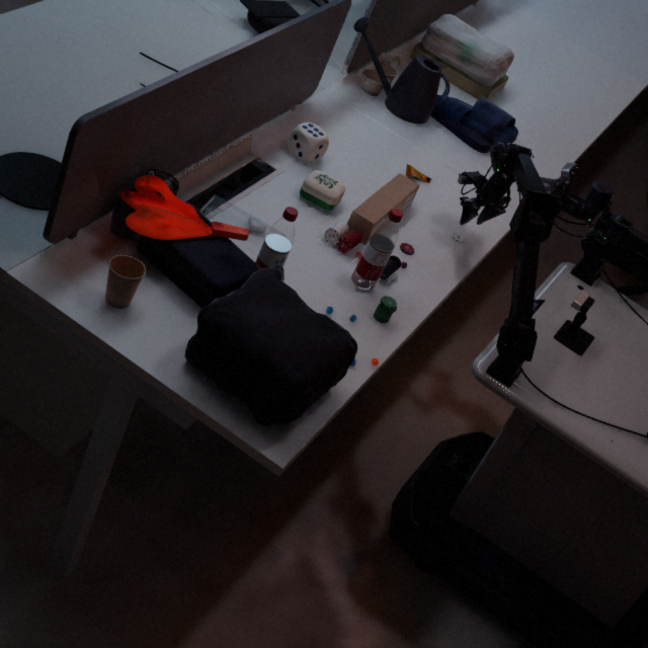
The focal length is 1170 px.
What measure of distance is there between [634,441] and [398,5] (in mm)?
1615

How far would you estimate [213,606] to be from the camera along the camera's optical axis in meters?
2.907

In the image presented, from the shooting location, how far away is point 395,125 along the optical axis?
3.499 m

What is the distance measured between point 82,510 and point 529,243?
47.23 inches

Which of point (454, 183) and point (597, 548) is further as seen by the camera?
point (454, 183)

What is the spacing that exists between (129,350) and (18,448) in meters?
0.838

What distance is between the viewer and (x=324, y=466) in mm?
3409

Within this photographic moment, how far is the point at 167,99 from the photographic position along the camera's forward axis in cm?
257.7

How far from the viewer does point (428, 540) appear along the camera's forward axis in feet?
10.406

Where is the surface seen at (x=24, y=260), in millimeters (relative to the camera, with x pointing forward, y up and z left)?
(2469, 134, 632)

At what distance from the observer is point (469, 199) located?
3008mm

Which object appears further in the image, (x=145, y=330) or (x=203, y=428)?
(x=203, y=428)

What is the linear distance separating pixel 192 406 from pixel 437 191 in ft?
4.090

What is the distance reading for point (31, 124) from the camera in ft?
9.334

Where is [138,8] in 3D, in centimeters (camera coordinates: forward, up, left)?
(347.2, 93.7, 55.2)

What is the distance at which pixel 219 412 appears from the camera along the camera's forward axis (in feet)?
7.673

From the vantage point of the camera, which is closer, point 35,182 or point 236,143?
point 35,182

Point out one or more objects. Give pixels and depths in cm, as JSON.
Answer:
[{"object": "slippers", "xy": [470, 123], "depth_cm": 359.3}, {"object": "black bag", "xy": [280, 358], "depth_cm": 228.7}, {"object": "dark watering can", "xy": [417, 103], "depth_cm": 350.5}, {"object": "dark case", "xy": [179, 277], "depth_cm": 256.5}, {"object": "white die", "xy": [312, 145], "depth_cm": 310.7}]
